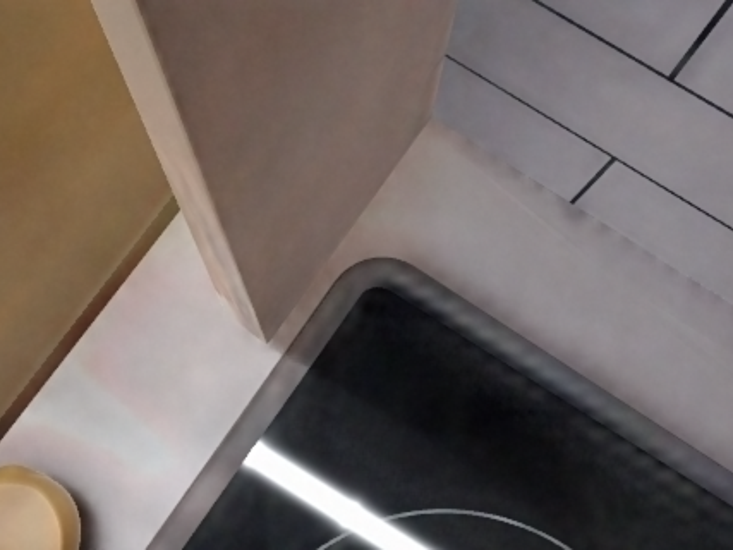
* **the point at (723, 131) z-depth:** 18 cm
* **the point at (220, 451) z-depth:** 22 cm
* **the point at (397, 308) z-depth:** 23 cm
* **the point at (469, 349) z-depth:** 23 cm
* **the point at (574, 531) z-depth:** 22 cm
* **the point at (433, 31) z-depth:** 19 cm
